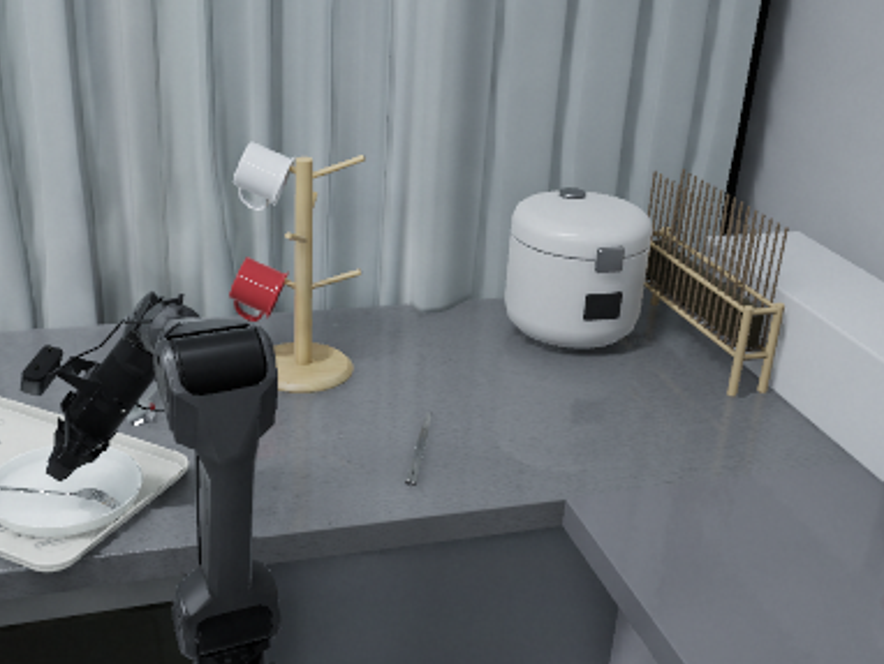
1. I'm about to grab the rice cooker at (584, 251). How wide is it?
About 0.21 meters
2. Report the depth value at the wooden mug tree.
About 1.63 meters
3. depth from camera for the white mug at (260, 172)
About 1.50 meters
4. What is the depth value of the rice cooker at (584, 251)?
About 1.64 meters
